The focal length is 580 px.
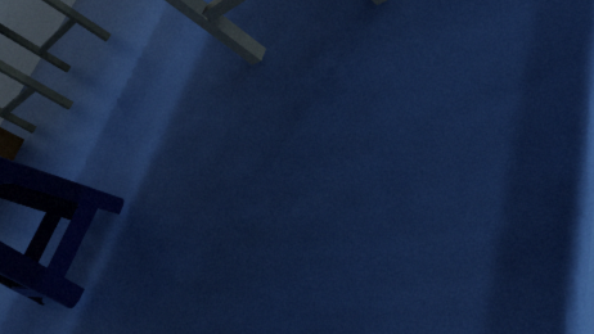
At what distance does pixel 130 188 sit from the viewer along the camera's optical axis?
5.739ft

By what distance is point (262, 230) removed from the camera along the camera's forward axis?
107.5 centimetres

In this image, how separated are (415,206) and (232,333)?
0.402 m

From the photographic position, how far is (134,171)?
180.0cm

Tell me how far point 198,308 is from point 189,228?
248 mm

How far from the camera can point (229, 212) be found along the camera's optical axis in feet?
3.961

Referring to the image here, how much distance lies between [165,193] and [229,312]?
22.77 inches

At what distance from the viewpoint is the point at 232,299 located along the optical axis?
3.409ft

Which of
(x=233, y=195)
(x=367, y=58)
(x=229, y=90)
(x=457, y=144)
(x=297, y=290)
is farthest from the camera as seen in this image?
(x=229, y=90)

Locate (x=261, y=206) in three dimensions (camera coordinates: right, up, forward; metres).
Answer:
(-0.068, -0.076, 1.122)

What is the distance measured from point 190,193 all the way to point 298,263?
53.4 cm

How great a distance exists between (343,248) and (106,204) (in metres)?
1.025

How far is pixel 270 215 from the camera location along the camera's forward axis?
1081mm

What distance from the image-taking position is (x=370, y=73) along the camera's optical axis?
1.061m

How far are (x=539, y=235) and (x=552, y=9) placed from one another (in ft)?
1.132

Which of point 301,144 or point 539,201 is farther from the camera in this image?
point 301,144

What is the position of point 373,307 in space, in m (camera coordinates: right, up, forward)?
(0.103, -0.188, 0.773)

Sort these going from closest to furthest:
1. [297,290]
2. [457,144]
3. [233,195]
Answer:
[457,144] < [297,290] < [233,195]

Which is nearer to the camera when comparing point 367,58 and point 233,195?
point 367,58

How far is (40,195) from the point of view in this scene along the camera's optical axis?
1.875m

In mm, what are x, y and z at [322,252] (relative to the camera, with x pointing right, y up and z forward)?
(40, -135, 912)

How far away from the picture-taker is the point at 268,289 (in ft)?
3.190

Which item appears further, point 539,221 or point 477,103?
point 477,103
